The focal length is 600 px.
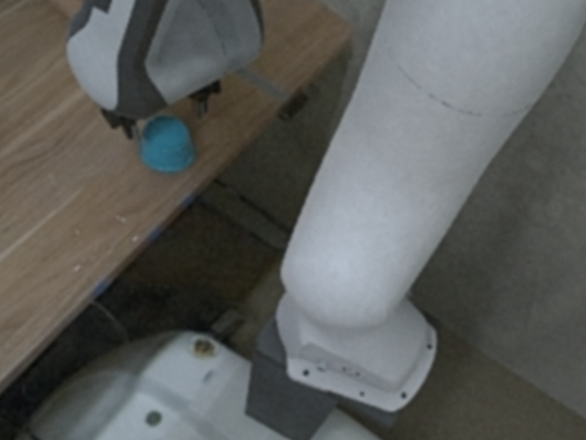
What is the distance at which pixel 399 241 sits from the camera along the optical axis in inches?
17.07

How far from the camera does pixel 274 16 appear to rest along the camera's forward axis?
1.10m

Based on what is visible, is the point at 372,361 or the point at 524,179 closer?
the point at 372,361

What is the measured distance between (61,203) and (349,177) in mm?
569

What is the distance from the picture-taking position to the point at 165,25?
50.9 cm

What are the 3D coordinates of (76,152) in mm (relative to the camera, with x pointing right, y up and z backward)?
(-283, 89, -929)

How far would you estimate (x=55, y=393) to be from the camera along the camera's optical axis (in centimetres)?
127.1

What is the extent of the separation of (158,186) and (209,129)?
12.3 centimetres

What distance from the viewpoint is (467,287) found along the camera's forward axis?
1521 mm

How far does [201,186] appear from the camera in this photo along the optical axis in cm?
93.6

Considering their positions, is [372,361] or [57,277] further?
[57,277]

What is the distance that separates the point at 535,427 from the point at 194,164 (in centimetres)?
129.6

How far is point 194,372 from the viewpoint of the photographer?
4.201 feet

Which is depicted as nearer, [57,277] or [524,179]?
[57,277]

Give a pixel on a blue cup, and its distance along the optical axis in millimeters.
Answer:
[171, 133], 911 millimeters

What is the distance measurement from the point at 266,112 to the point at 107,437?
71.0 centimetres

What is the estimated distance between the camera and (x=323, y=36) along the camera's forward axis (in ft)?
3.59

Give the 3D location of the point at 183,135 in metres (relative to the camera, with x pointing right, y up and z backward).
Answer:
(-0.142, 0.116, -0.911)
